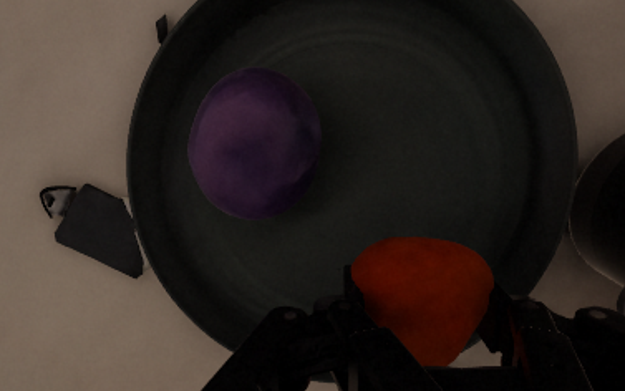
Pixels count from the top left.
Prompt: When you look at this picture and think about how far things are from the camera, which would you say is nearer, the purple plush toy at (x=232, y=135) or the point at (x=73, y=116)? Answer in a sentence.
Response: That would be the purple plush toy at (x=232, y=135).

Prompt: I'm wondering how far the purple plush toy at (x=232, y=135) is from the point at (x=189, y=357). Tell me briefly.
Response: About 19.9 centimeters, straight-line.

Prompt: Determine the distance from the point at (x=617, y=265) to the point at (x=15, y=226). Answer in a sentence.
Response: That's roughly 38.0 centimeters.

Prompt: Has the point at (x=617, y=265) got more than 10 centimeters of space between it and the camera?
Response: yes

